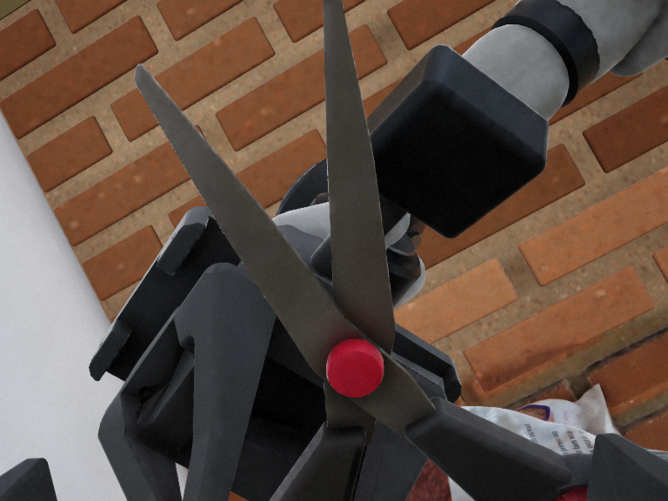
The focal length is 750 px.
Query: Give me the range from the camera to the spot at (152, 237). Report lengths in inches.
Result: Approximately 33.5 in
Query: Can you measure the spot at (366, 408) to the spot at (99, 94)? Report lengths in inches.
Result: Approximately 31.8 in
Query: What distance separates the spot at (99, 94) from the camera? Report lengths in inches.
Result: Approximately 34.0 in
